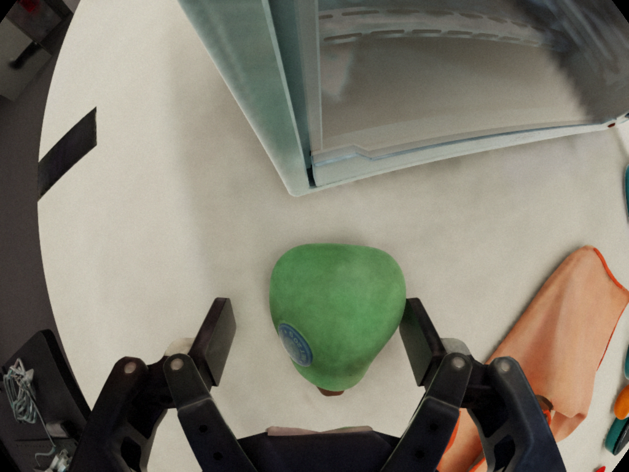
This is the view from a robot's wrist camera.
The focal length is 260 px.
### How do the point at [307, 347] and the point at [496, 334] compare, which is closer to the camera?
The point at [307, 347]

### How do the green plush toy at [344, 286] and the point at [168, 230] compare, which is closer to the camera?
The green plush toy at [344, 286]

### How do the point at [434, 273] and the point at [498, 381] compare, which is closer to the camera?
The point at [498, 381]

